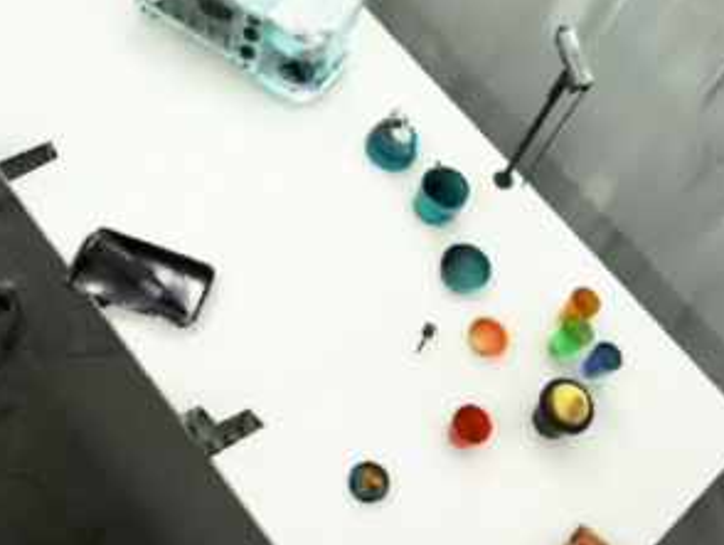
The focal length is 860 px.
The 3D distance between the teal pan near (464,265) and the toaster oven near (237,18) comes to 69 cm.
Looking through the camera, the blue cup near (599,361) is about 173 cm away.
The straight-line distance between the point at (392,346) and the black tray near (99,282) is 56 cm.
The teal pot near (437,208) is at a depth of 178 cm.
